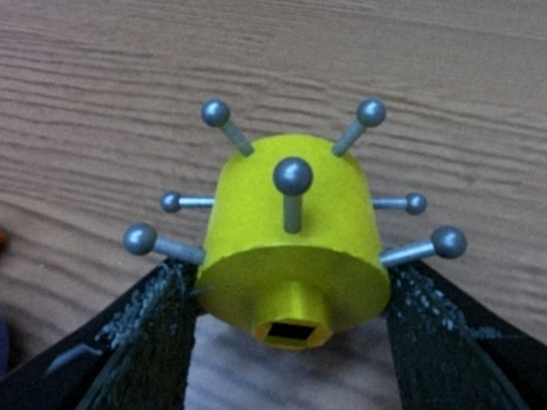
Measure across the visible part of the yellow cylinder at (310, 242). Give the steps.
Actual size ≈ 6.5 cm
Opposite edges: (201, 113), (373, 317)
Size in pixels = √((373 - 201)² + (317 - 113)²) = 267 px
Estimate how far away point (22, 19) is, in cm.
25.0
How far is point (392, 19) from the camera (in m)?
0.242
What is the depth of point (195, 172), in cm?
16.4
